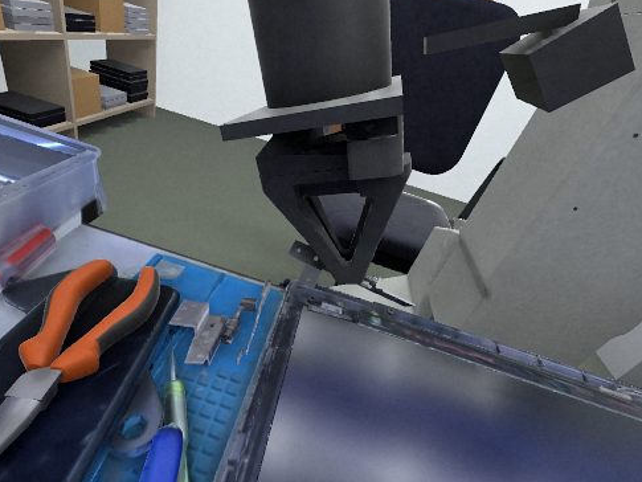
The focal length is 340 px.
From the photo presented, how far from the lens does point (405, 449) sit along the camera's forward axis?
0.176 m

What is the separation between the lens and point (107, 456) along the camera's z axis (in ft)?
0.444

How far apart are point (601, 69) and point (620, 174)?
307mm

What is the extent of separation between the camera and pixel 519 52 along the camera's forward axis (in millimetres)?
142

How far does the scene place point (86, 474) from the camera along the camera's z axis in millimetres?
112

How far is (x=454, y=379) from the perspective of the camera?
23.1cm

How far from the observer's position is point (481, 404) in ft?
0.722

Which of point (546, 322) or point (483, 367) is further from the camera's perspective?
point (546, 322)

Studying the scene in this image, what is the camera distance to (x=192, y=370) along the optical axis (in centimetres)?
18.3

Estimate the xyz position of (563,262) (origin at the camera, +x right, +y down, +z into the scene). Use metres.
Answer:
(0.266, 0.027, 0.421)

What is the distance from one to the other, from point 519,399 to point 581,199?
0.246 m

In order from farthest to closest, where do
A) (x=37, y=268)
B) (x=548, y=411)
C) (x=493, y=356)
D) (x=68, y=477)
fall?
(x=493, y=356), (x=548, y=411), (x=37, y=268), (x=68, y=477)

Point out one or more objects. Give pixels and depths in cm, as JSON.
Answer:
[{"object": "silver hinge bracket", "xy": [187, 315], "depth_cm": 19.3}, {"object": "orange pliers", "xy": [23, 411], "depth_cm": 11.3}, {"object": "red screwdriver", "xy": [29, 242], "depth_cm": 19.9}]

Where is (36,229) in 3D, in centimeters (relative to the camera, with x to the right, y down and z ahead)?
(-19.3, -0.7, 20.8)

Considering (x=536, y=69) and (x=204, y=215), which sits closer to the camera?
(x=536, y=69)

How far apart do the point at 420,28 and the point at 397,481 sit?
127.2 cm

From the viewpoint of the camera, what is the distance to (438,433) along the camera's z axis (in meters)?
0.191

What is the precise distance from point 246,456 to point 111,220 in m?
1.634
